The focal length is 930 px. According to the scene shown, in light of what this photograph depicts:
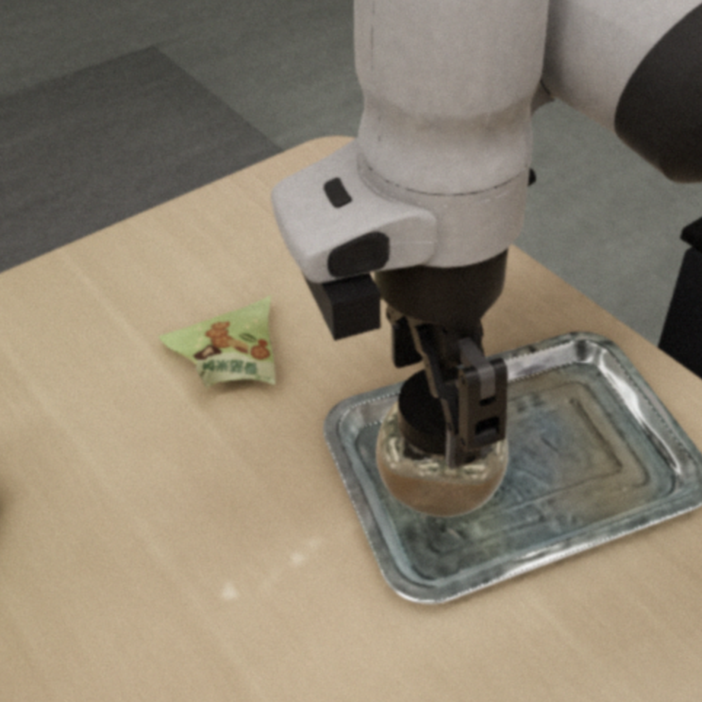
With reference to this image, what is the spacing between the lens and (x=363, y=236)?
447mm

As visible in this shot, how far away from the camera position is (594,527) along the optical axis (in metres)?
0.641

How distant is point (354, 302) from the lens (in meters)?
0.457

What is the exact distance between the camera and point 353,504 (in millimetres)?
663

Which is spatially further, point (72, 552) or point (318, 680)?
point (72, 552)

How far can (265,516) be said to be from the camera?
2.225 feet

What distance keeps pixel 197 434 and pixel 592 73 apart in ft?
1.430

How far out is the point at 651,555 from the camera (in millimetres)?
642

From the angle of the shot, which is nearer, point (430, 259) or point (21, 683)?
point (430, 259)

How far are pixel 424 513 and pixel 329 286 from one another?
0.841 feet

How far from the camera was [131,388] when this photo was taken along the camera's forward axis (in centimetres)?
76.8

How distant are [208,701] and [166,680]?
0.031 meters

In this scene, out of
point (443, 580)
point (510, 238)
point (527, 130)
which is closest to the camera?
point (527, 130)

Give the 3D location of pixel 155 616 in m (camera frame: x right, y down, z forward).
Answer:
(-0.127, 0.174, 0.628)

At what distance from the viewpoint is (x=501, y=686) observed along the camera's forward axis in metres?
0.584

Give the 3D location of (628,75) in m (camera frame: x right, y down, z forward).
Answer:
(0.121, -0.120, 0.394)

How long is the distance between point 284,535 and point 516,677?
187 millimetres
